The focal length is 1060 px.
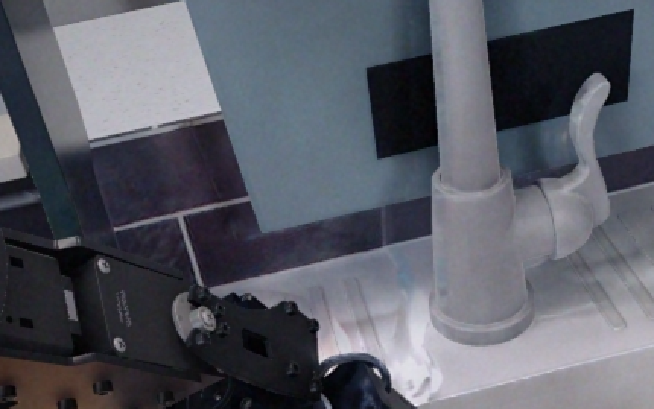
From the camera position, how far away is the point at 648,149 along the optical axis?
0.544 metres

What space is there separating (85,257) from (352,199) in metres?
0.225

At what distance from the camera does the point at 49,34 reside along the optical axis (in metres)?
0.445

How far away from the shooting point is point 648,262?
19.81 inches

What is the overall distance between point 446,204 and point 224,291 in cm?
14.4

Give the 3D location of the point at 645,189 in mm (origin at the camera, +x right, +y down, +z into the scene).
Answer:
(168, -8, 554)

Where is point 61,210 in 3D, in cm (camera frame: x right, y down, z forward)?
(-10.2, 0.2, 41.1)

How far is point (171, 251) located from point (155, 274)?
0.237 meters

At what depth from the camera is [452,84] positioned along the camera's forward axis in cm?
41.8

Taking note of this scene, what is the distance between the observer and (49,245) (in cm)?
26.4

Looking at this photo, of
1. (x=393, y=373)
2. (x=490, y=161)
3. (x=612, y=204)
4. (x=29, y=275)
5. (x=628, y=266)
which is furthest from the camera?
(x=612, y=204)

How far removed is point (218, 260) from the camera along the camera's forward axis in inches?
20.96

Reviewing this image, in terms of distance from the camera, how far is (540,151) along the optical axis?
48.9 centimetres

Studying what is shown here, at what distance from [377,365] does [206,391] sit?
5.7 cm

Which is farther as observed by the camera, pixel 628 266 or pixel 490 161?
pixel 628 266

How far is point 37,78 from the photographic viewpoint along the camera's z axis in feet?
1.302
